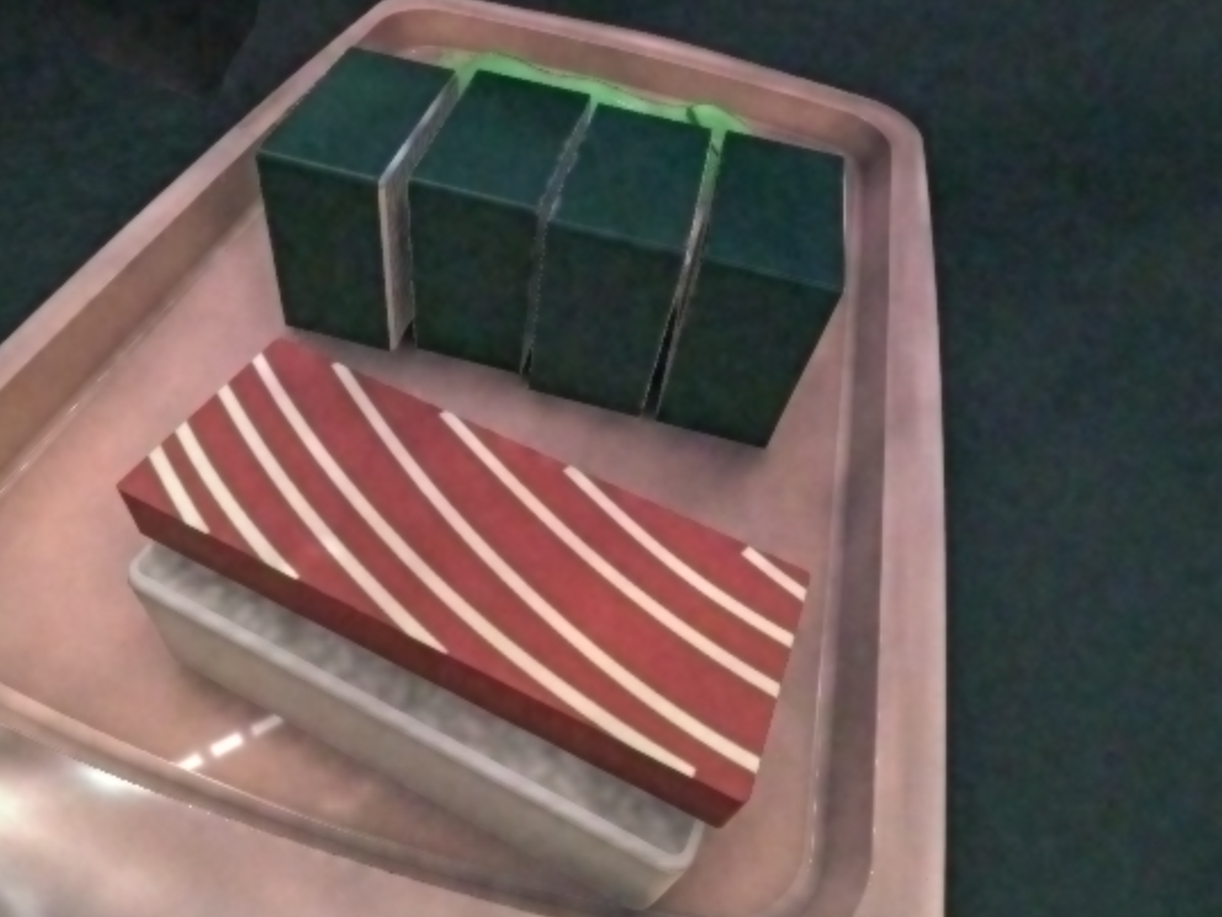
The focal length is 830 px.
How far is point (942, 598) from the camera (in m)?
0.121
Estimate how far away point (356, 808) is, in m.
0.102
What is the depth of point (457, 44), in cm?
22.5
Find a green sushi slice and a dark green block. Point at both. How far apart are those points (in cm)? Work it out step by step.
Green sushi slice: at (598, 245), depth: about 12.1 cm
Dark green block: at (780, 252), depth: about 12.2 cm
Difference in the image plane: about 2.7 cm
Depth difference = 12.2 - 12.1 = 0.1 cm
Straight-line distance = sqrt(difference in the image plane^2 + depth difference^2) = sqrt(2.7^2 + 0.1^2) = 2.7 cm
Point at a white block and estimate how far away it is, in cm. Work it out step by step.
Location: (340, 696)
Edge pixels: (130, 583), (681, 873)
Size in pixels = sqrt((681 - 130)^2 + (873 - 583)^2) = 623 px
Actual size: about 6.7 cm
Distance from the camera = focal length * actual size / size in pixels = 830 * 6.7 / 623 = 8.9 cm
